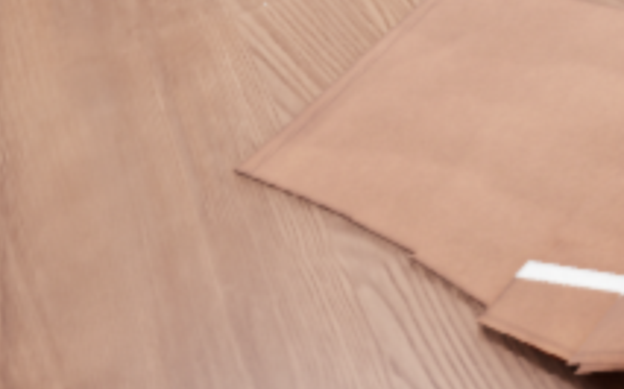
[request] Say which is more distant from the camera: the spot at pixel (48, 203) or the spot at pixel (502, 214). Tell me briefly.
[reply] It's the spot at pixel (48, 203).
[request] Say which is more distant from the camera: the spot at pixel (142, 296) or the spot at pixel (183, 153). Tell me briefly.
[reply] It's the spot at pixel (183, 153).
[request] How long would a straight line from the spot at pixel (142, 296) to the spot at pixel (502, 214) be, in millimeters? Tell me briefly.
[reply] That's roughly 271mm.
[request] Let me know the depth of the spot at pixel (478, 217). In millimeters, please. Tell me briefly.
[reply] Roughly 700mm.
